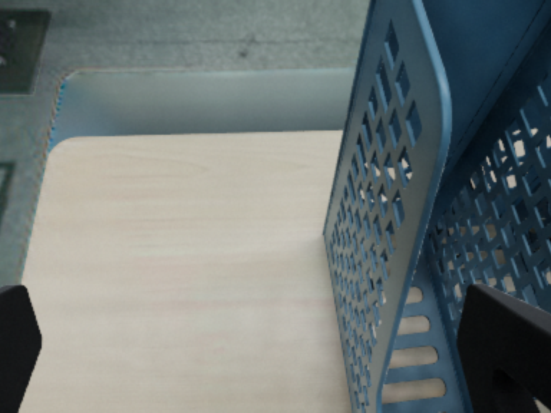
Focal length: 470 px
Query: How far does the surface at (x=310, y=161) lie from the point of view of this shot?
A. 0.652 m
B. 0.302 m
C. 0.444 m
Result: C.
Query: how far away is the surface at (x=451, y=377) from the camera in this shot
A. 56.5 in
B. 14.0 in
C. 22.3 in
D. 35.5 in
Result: B.
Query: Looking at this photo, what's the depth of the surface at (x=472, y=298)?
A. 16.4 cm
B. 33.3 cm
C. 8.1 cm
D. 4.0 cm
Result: C.
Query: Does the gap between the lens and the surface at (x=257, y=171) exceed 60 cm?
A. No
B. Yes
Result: A.
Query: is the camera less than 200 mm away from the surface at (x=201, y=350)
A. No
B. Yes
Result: A.
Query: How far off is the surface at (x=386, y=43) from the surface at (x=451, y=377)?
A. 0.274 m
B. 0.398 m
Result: A.
